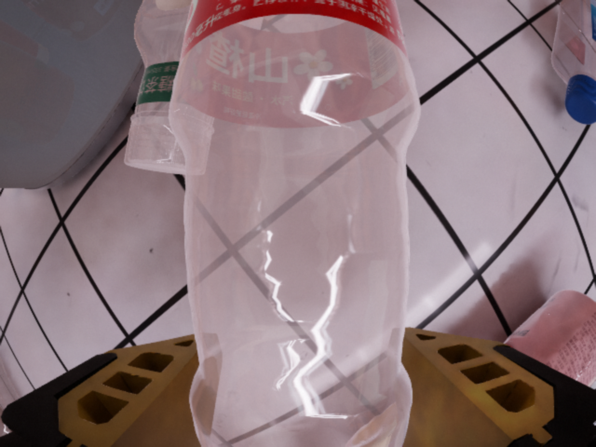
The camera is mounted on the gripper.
Q: Depth-wise, the point at (7, 328) or the point at (574, 148): which comes first? Return JSON.
A: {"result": "point at (574, 148)"}
Q: Work out how far the point at (423, 6) is from the camera's viewpoint. In cm, please. A rough figure will do. Return JSON.
A: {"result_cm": 14}
Q: Tell me how far into the scene the point at (440, 57) sits, measured from the camera. In cm, please. A rough figure will do. Return JSON.
A: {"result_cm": 14}
Q: what depth is the point at (523, 169) at
In cm, please. A rough figure will do. Return JSON.
A: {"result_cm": 13}
Q: Where along the depth axis is the point at (473, 83), counting from the camera (cm)? A rough figure will do. Return JSON.
A: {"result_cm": 14}
Q: The point at (437, 142) closer than 7 cm to the lens? Return JSON.
A: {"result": false}
